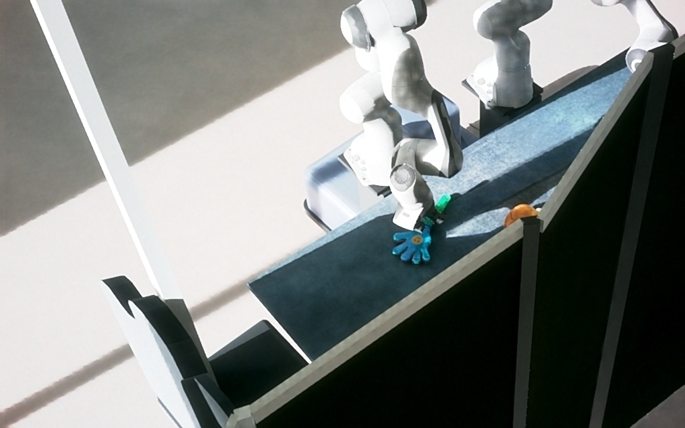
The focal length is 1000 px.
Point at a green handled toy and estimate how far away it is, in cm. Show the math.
Pixel: (412, 239)
Edge pixels: (394, 239), (430, 242)
Span in the image = sqrt((430 - 394)**2 + (242 - 239)**2) = 36 px
True span ~ 10.6 cm
Depth = focal length * true span / span in the image = 1000 * 10.6 / 36 = 294.4 cm
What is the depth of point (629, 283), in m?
2.257
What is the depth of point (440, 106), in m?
2.513
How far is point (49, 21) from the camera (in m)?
1.808
